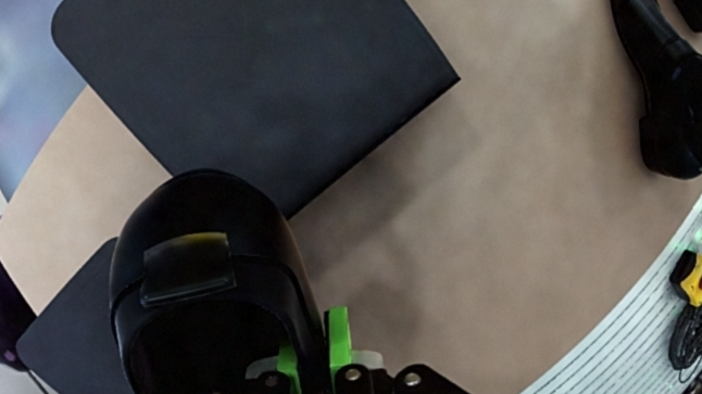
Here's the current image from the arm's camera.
Q: What side-to-side motion aligns the claw with the black shoe seen at <689, 117>? I need it in mm. Reply in plain English.
A: Measured left/right from the fingertips, the black shoe seen at <689, 117> sits 361mm right.
Q: Is moving up or moving down in the wrist cam view what aims the gripper at the black shoe seen at <689, 117>? Reply in plain English.
A: In the gripper's camera frame, the direction toward the black shoe seen at <689, 117> is up.
Q: how far ahead of the gripper tips is the black shoe seen at <689, 117> along its axis
I need it in mm. Reply in plain English.
A: The along-axis distance from the fingertips to the black shoe seen at <689, 117> works out to 100mm.
